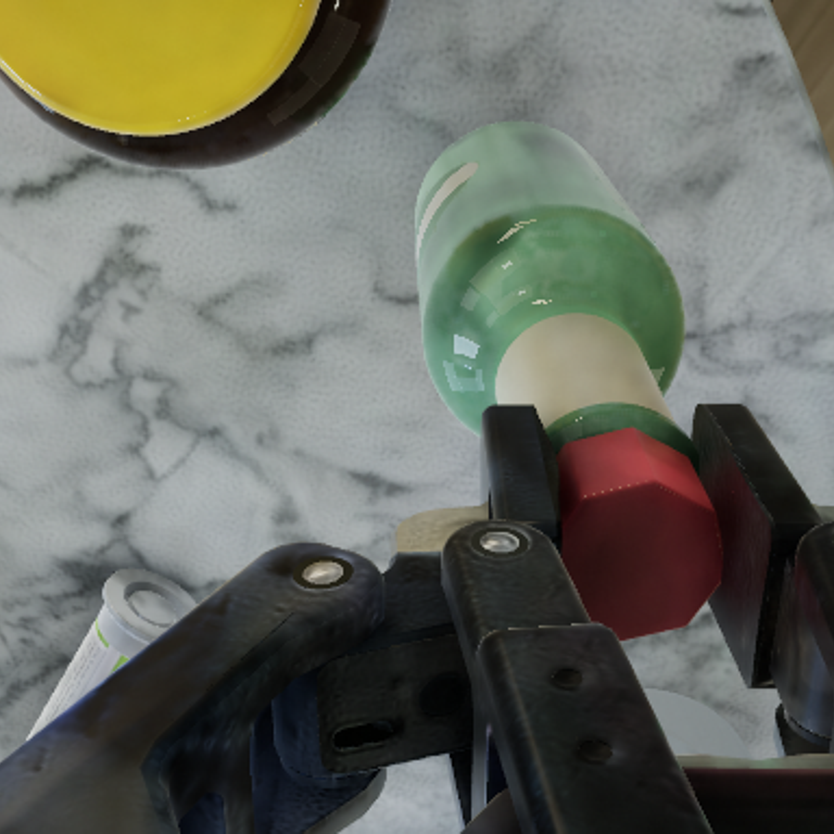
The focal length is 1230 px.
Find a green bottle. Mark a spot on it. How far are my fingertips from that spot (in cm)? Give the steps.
Where the fingertips would meet: at (607, 467), depth: about 17.2 cm
Green bottle: at (585, 302), depth: about 20.7 cm
Forward = object depth - fingertip depth = 20.7 - 17.2 = 3.5 cm
Right of the fingertips: about 0.3 cm
Down from the fingertips: about -2.6 cm
Distance = sqrt(forward^2 + right^2 + down^2) = sqrt(3.5^2 + 0.3^2 + (-2.6)^2) = 4.4 cm
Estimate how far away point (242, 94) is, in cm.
18.5
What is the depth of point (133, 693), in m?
0.104
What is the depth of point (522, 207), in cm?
22.3
